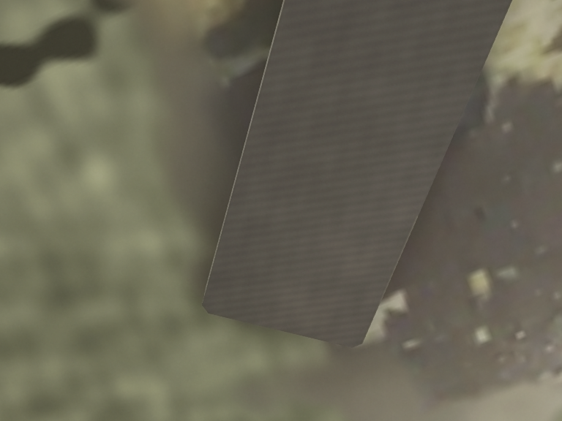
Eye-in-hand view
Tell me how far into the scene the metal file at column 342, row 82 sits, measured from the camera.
about 7.7 centimeters

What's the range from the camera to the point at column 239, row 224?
about 8.6 centimeters

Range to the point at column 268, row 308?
about 9.2 centimeters

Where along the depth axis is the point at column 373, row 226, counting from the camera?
about 8.5 centimeters

